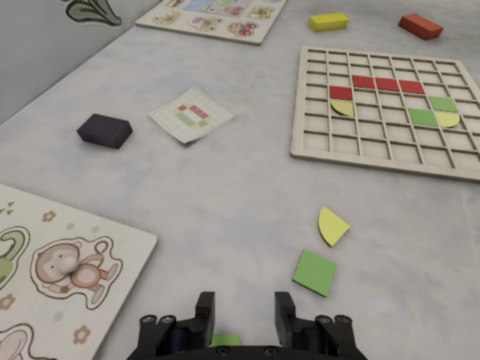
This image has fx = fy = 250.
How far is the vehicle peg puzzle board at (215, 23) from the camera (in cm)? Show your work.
True size ≈ 23.5 cm
Edges: (135, 23), (274, 23)
Size in pixels = 274 − 135 = 139 px
Depth = focal length × true size / size in pixels = 250 × 23.5 / 139 = 42.3 cm
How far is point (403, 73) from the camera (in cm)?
34.3
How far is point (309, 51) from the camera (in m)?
0.38
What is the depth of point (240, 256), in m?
0.20
